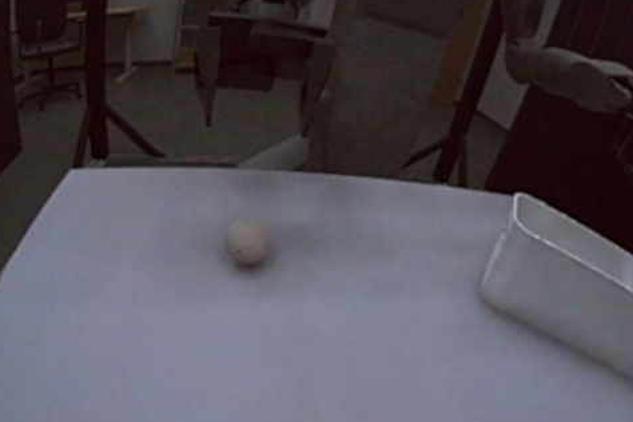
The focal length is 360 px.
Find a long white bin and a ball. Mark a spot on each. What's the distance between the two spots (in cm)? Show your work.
Long white bin: at (617, 298), depth ~ 26.6 cm
Ball: at (251, 243), depth ~ 28.8 cm
Difference in the image plane ~ 33.5 cm
Depth difference = 28.8 - 26.6 = 2.2 cm
Total distance = sqrt(difference in the image plane**2 + depth difference**2) = sqrt(33.5**2 + 2.2**2) = 33.6 cm
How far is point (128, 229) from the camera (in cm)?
31.0
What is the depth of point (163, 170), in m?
0.407
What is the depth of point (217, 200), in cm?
37.9
